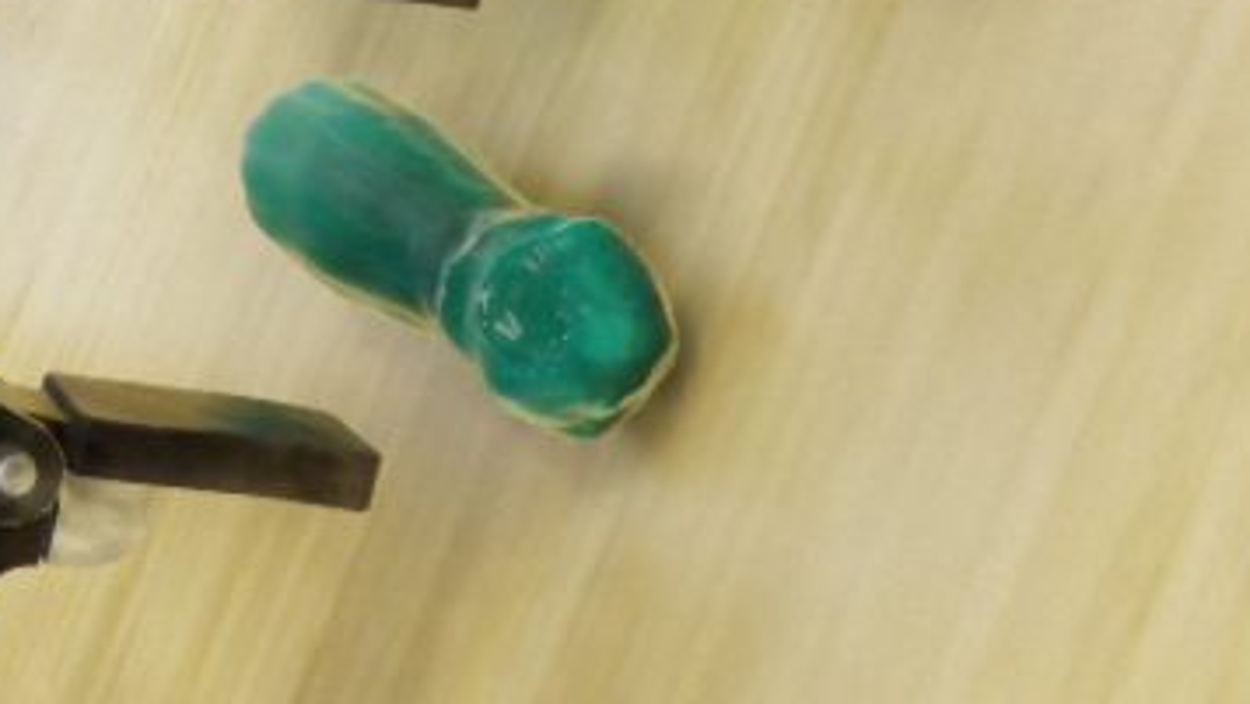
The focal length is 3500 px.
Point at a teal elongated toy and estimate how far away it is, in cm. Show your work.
Position in the image: (341, 152)
Opposite edges: (405, 325), (503, 181)
Apparent size = √((503 − 405)² + (325 − 181)²) = 174 px
Real size ≈ 2.2 cm
Depth = focal length × real size ÷ apparent size = 3500 × 2.2 ÷ 174 = 44.3 cm
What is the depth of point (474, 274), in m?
0.41
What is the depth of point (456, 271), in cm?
40.8
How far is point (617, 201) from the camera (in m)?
0.43
